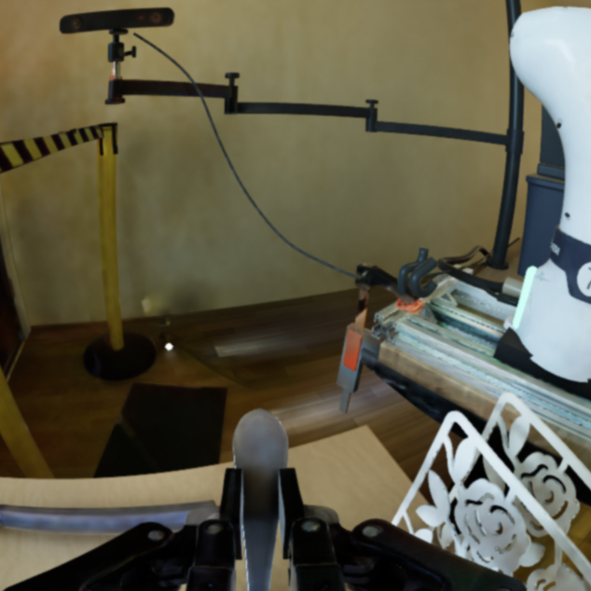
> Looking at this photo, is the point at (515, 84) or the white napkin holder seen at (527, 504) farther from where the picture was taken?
point at (515, 84)
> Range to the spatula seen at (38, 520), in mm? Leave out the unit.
170
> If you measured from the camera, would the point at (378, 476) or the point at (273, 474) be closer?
point at (273, 474)
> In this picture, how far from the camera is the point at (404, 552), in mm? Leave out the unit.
85
